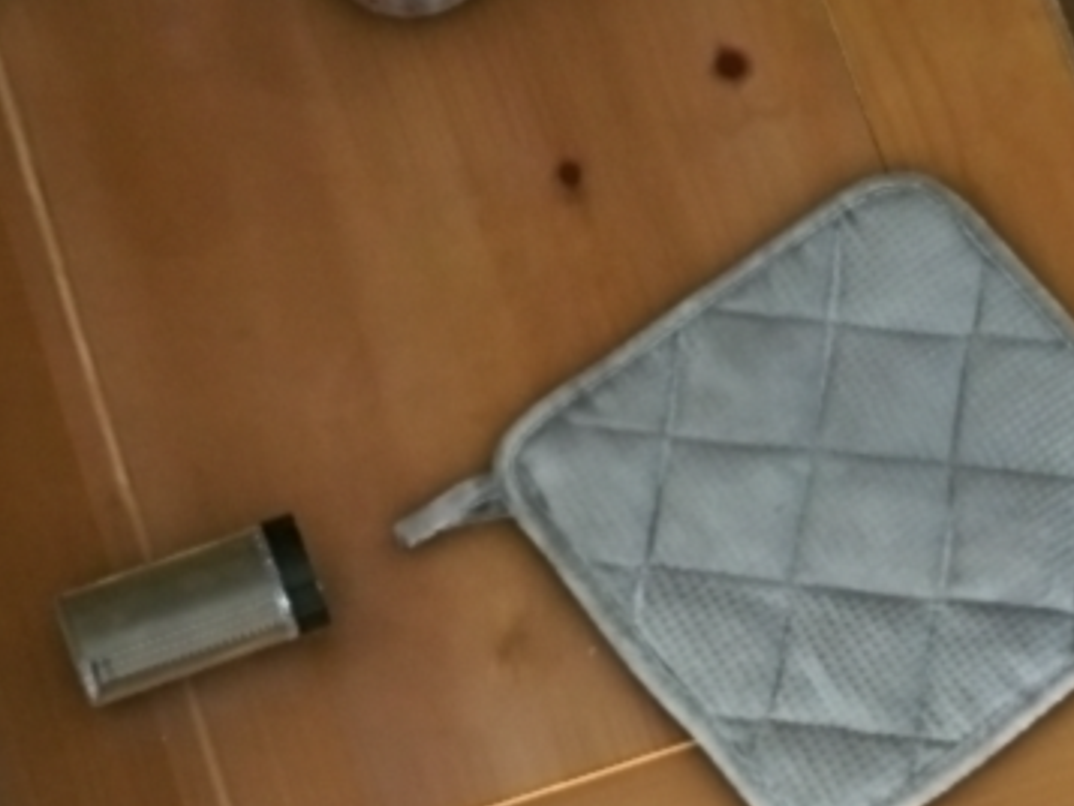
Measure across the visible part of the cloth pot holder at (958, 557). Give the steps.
Physical size ≈ 21.1 cm
Edges: (653, 322), (995, 749)
Apparent size = sqrt((995 - 653)^2 + (749 - 322)^2) = 547 px
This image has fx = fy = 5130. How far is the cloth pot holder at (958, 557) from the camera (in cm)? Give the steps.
Depth = focal length * physical size / apparent size = 5130 * 21.1 / 547 = 197.9 cm
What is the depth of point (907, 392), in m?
1.901
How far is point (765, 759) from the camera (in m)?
1.849
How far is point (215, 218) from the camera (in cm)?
192.9
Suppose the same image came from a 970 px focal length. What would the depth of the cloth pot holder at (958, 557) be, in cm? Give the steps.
Depth = focal length * physical size / apparent size = 970 * 21.1 / 547 = 37.4 cm
